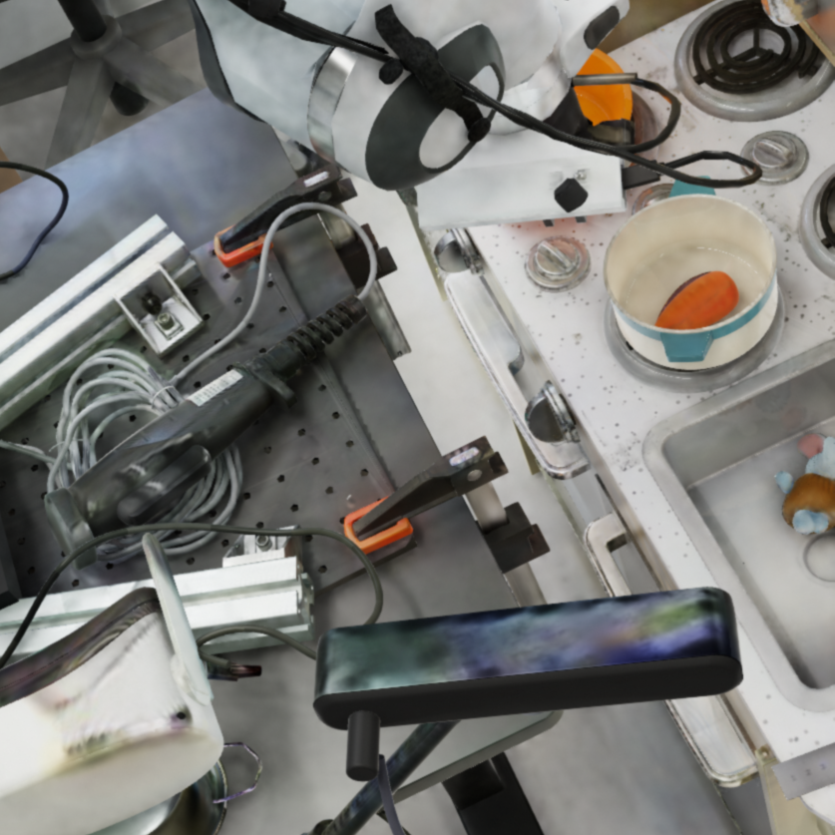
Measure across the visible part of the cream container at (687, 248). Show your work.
Physical size ≈ 13.1 cm
Opposite edges: (629, 344), (758, 215)
Size in pixels = sqrt((758 - 629)^2 + (344 - 215)^2) = 182 px
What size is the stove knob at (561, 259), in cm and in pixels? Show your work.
Physical size ≈ 3.7 cm
Opposite edges: (533, 259), (580, 259)
Size in pixels = 580 - 533 = 47 px
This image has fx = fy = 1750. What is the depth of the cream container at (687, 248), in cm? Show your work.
Distance from the camera = focal length * physical size / size in pixels = 1750 * 13.1 / 182 = 126.0 cm
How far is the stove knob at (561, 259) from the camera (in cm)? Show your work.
Distance from the camera = focal length * physical size / size in pixels = 1750 * 3.7 / 47 = 137.8 cm
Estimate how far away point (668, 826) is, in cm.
171.7
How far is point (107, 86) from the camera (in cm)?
228.8
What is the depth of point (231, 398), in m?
1.138
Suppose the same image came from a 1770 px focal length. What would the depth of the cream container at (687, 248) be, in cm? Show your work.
Distance from the camera = focal length * physical size / size in pixels = 1770 * 13.1 / 182 = 127.4 cm
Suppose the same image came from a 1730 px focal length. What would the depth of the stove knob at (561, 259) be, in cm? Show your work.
Distance from the camera = focal length * physical size / size in pixels = 1730 * 3.7 / 47 = 136.2 cm
